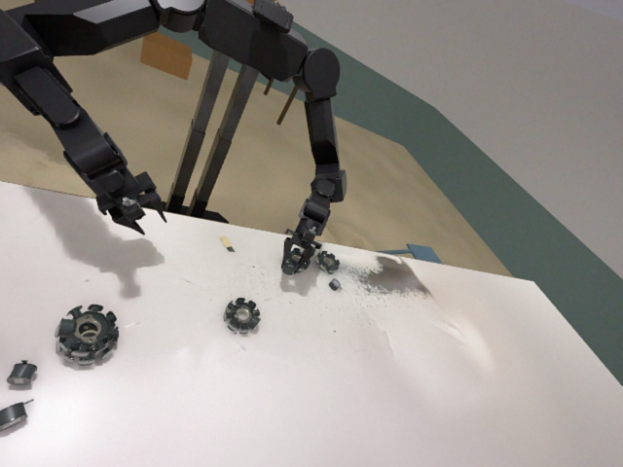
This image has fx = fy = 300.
Can you estimate how far the dark grey toothed ring at <238, 305> is from the loose coil at <19, 377>? -> 14.9 in
Compute the depth of the loose coil at <19, 377> in camera coordinates. -> 17.4 in
Estimate the depth separation of the spot at <186, 29> relative to the spot at <81, 53>. -> 4.1 in
Need depth of the dark grey toothed ring at <238, 305> from the camera. -> 28.2 in
How far back from the lens is the spot at <215, 48>? -> 29.9 in
Work out how far the spot at <186, 159> is from the camera's viewpoint. -> 43.5 in
The spot at <252, 75>: more than 78 in from the lens or not? Answer yes or no. -> no
Which of these two is further from the camera: the spot at <7, 78>, the spot at <97, 52>? -> the spot at <97, 52>
